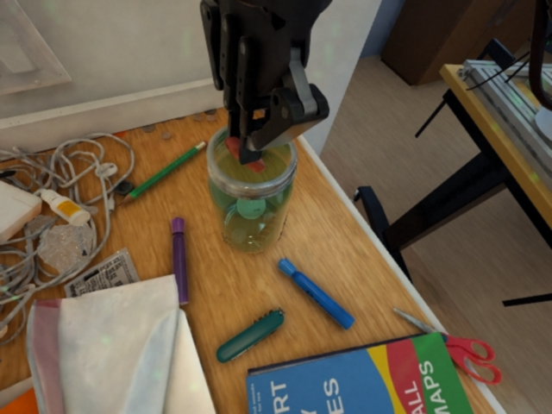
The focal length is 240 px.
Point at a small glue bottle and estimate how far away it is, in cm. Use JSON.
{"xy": [72, 217], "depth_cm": 30.9}
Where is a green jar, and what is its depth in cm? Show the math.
Position in the image: (240, 234)
Opposite edges: (213, 212), (287, 217)
Size in pixels = sqrt((287 - 213)^2 + (217 - 212)^2) = 74 px
True size ≈ 8.7 cm
Depth = focal length * true size / size in pixels = 240 * 8.7 / 74 = 28.2 cm
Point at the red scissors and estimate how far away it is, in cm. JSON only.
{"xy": [462, 348], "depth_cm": 30.7}
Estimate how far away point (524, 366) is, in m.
0.991
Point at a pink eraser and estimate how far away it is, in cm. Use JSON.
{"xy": [230, 142], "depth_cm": 21.6}
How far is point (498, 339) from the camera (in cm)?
103.2
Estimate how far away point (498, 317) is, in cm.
107.8
